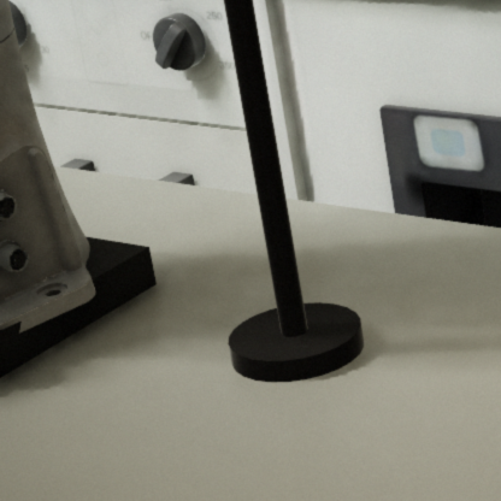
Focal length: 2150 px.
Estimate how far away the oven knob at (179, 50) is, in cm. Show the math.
Actual size ≈ 4.0 cm
Endpoints: (179, 13), (179, 71)
Size in the image = 71 - 13 = 58 px
Distance = focal length × actual size / size in the image = 2150 × 4.0 / 58 = 148.3 cm
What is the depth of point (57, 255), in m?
1.18
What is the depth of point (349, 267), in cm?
121.9
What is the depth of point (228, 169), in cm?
152.7
